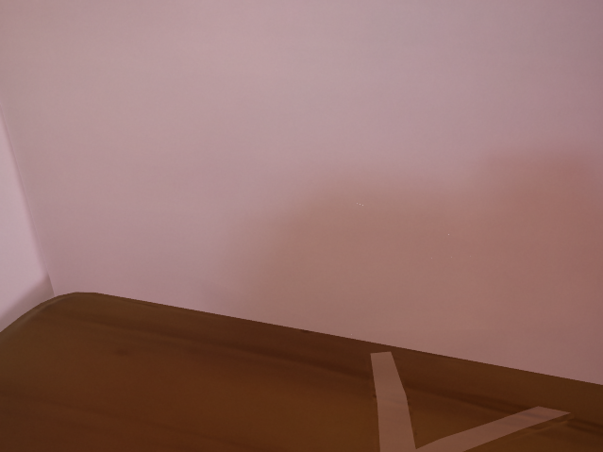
(1) Any idea how far pixel x=232, y=378 is from the translucent strip at x=393, y=431?
[A] 0.068 m [B] 0.107 m [C] 0.168 m
Solution: [A]
(2) Any idea how far pixel x=142, y=372 is from pixel x=33, y=430?
[A] 0.076 m [B] 0.044 m [C] 0.025 m
Solution: [B]
(3) Any idea how far pixel x=236, y=358 is from pixel x=154, y=329?
[A] 0.009 m [B] 0.004 m [C] 0.040 m [D] 0.019 m
Solution: [C]
(4) Any idea how far pixel x=393, y=349 is from pixel x=277, y=429?
[A] 0.054 m [B] 0.036 m [C] 0.079 m [D] 0.025 m
Solution: [A]
(5) What's the range from the camera to the translucent strip at x=393, y=431?
[A] 0.494 m [B] 0.275 m
Solution: [A]
